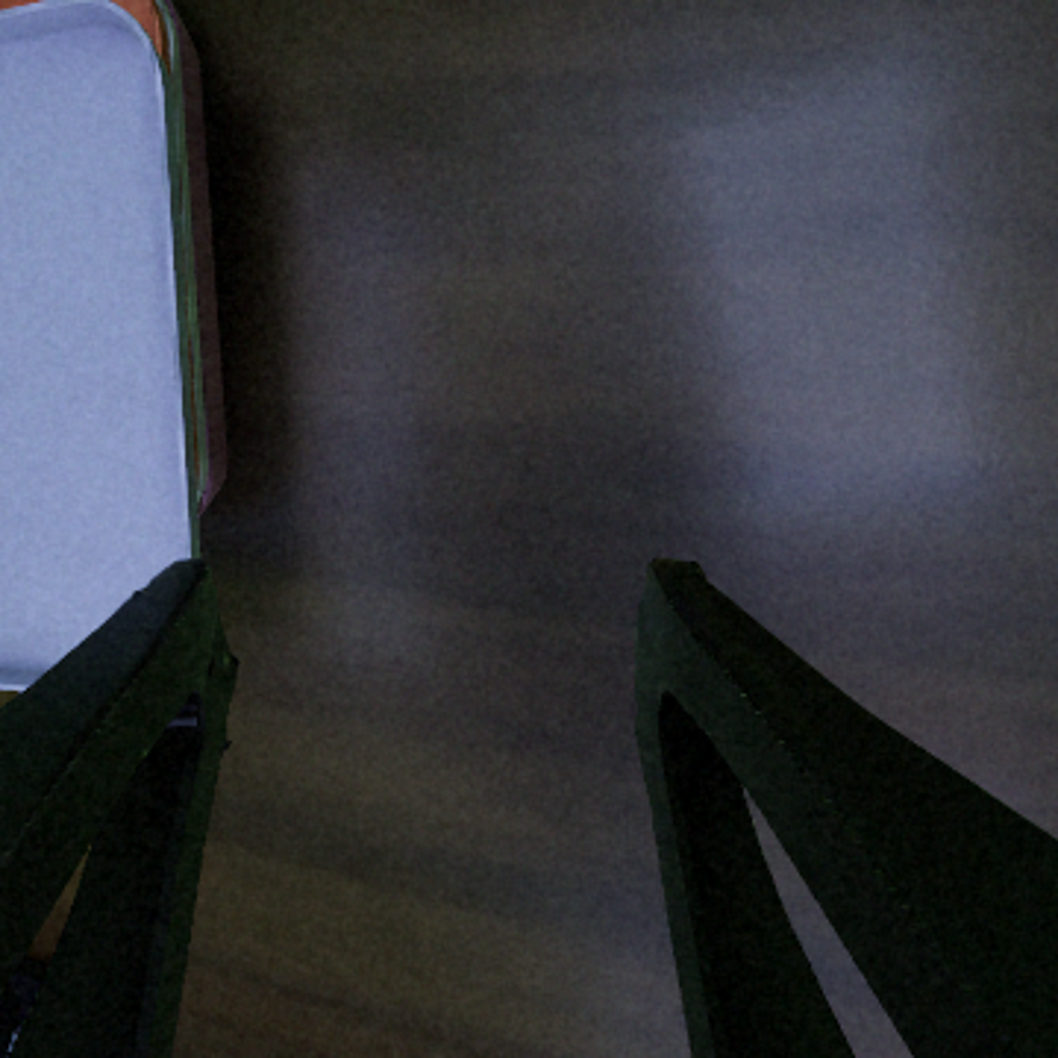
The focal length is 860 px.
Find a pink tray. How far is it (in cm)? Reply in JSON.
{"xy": [198, 216], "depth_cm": 34.8}
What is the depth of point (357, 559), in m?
0.384
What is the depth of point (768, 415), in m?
0.317
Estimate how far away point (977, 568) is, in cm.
30.3
